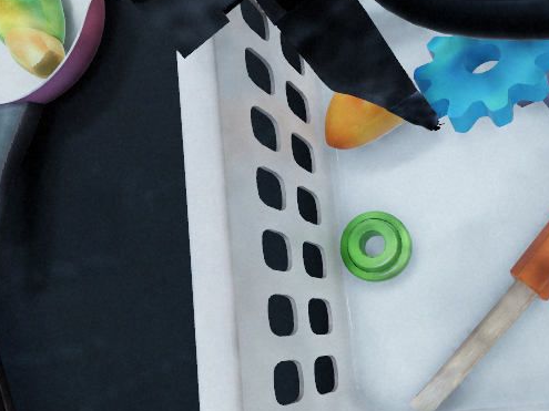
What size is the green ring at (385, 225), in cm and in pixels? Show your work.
Physical size ~ 3.4 cm
Edge pixels: (350, 272), (401, 221)
Size in pixels = sqrt((401 - 350)**2 + (272 - 221)**2) = 72 px
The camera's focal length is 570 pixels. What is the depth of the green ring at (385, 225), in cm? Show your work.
Depth = focal length * physical size / size in pixels = 570 * 3.4 / 72 = 26.9 cm
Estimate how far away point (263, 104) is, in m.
0.23
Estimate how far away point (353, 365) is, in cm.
27.2
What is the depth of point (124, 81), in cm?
34.0
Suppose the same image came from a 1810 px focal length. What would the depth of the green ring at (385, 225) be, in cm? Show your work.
Depth = focal length * physical size / size in pixels = 1810 * 3.4 / 72 = 85.5 cm
